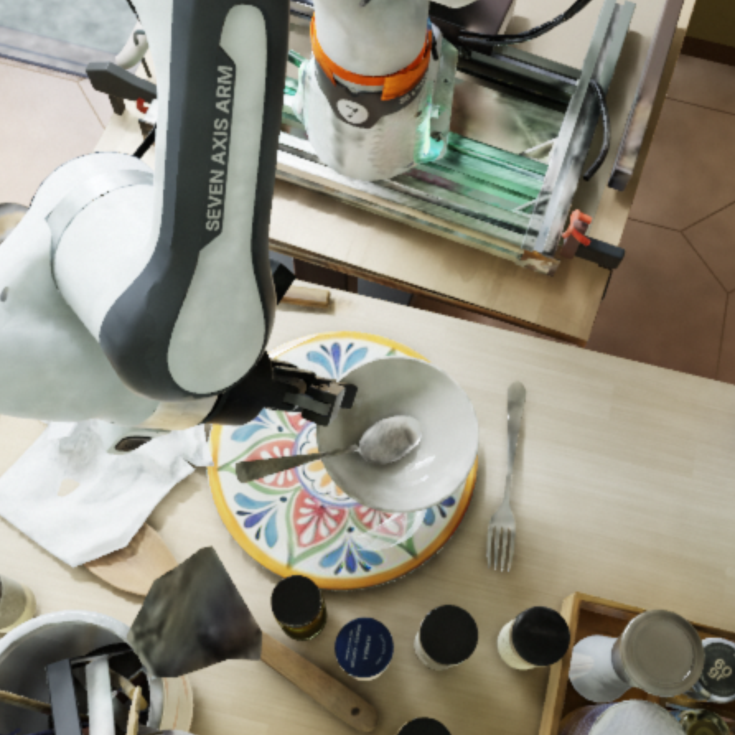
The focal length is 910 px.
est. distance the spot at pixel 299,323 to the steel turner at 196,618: 41 cm
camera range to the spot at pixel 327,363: 95 cm
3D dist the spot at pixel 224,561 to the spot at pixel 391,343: 28 cm
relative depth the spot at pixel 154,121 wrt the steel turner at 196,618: 45 cm
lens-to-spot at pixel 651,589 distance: 88 cm
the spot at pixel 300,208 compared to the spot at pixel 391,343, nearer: the spot at pixel 391,343
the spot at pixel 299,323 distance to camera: 98 cm
